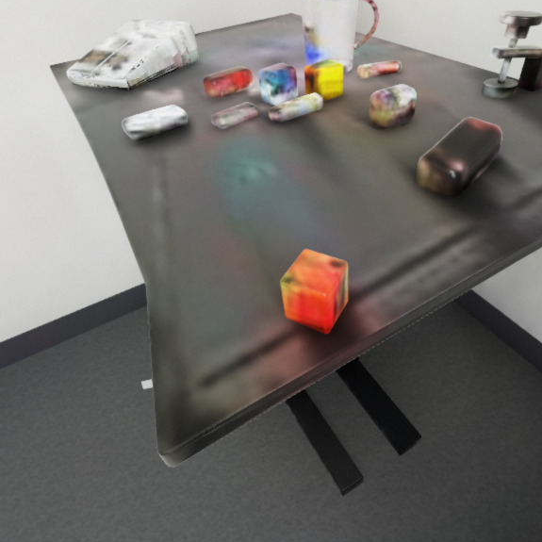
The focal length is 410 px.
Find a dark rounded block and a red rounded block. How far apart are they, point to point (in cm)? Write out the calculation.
Dark rounded block: at (461, 159), depth ≈ 42.2 cm
Red rounded block: at (240, 77), depth ≈ 69.0 cm
Gap across the image ≈ 33.6 cm
Depth gap = 69.0 - 42.2 = 26.8 cm
Total distance = √(gap across the image² + depth gap²) = √(33.6² + 26.8²) = 43.0 cm
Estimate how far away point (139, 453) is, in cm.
105.2
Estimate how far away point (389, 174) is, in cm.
47.0
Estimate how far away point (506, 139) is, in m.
0.509
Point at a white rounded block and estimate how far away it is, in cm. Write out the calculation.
Location: (163, 115)
Edge pixels: (125, 131), (185, 111)
Size in the image = √((185 - 125)² + (131 - 111)²) = 63 px
Physical size ≈ 9.0 cm
Depth = focal length × physical size / size in the image = 410 × 9.0 / 63 = 58.6 cm
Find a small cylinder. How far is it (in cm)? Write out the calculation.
Location: (391, 68)
Edge pixels: (357, 72), (401, 65)
Size in the image = √((401 - 357)² + (72 - 65)²) = 45 px
Physical size ≈ 8.0 cm
Depth = focal length × physical size / size in the image = 410 × 8.0 / 45 = 72.9 cm
